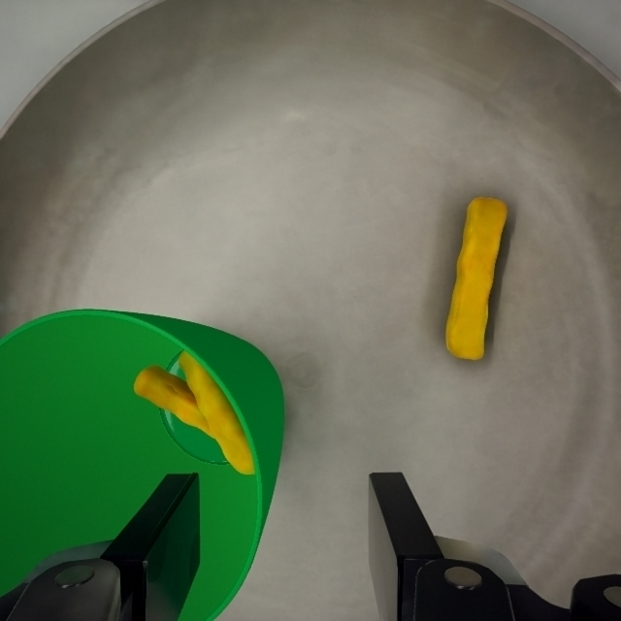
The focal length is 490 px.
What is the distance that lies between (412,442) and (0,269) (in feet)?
0.534

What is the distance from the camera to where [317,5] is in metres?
0.155

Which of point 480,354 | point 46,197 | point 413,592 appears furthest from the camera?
point 46,197

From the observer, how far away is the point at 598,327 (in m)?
0.165

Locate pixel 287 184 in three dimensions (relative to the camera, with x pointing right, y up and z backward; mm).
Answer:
(-8, 46, -180)

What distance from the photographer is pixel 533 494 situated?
17.3 centimetres

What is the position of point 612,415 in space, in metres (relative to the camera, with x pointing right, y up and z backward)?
(0.100, -0.035, -0.164)

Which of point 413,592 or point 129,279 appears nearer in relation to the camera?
point 413,592

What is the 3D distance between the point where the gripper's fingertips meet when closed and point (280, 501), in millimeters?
78

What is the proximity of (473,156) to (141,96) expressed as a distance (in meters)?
0.118

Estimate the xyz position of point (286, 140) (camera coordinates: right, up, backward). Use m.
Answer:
(-0.009, 0.062, -0.179)

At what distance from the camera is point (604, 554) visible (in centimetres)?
15.9

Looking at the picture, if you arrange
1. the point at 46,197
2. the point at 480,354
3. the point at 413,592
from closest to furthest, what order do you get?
1. the point at 413,592
2. the point at 480,354
3. the point at 46,197

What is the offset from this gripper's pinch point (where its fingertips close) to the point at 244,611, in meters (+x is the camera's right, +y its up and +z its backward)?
(-0.020, -0.069, -0.078)

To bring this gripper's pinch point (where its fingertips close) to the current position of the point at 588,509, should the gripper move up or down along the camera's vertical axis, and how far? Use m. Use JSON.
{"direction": "down", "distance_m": 0.020}

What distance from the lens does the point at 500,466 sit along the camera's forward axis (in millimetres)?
174

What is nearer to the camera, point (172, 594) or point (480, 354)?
point (172, 594)

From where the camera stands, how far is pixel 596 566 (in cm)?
16.0

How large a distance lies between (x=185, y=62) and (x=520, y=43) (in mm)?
107

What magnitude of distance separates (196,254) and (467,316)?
10.0cm

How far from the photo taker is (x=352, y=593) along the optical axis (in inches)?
7.26

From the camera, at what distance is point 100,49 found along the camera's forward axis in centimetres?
15.7

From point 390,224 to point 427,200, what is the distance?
0.60 inches

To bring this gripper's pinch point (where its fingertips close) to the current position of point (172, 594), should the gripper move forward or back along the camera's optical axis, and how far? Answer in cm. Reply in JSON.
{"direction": "back", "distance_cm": 2.4}

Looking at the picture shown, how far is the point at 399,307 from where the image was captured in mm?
175

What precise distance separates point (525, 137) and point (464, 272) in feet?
0.158

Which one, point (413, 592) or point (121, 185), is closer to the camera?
point (413, 592)
